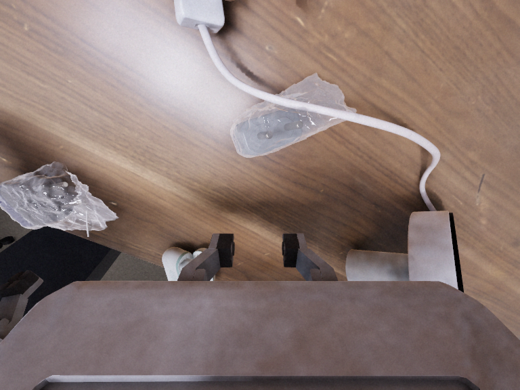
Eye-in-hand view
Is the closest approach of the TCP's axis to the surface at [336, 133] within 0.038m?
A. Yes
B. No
B.
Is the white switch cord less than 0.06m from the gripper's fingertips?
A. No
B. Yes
A.
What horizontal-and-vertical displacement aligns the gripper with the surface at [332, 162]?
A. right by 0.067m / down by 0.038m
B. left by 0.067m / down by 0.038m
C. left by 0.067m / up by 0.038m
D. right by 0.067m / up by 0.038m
D.
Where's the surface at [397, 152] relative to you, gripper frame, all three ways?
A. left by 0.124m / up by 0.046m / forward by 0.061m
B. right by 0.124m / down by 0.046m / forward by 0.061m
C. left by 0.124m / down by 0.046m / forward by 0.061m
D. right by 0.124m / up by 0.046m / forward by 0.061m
D.
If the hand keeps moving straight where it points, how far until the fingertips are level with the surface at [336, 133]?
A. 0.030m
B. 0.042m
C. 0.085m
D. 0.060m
D.
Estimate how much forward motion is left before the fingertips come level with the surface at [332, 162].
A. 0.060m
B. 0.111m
A.
